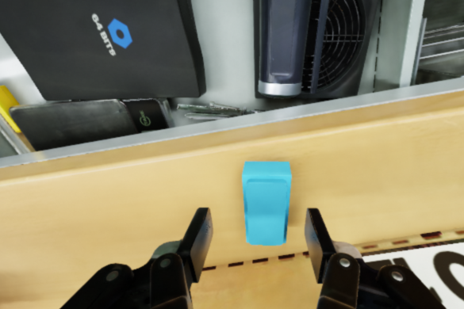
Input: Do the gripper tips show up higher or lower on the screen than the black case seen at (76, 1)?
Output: The gripper tips are lower in the picture.
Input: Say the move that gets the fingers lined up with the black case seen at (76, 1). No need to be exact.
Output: Shift 7 inches left and 6 inches up.
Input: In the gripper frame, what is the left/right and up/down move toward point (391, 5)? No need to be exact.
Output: Needs 5 inches right and 5 inches up to point at point (391, 5).
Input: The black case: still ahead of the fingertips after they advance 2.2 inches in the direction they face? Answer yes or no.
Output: yes
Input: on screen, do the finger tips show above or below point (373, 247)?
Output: The finger tips appear above point (373, 247) in the image.
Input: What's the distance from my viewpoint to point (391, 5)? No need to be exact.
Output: The camera is 8 inches from point (391, 5).
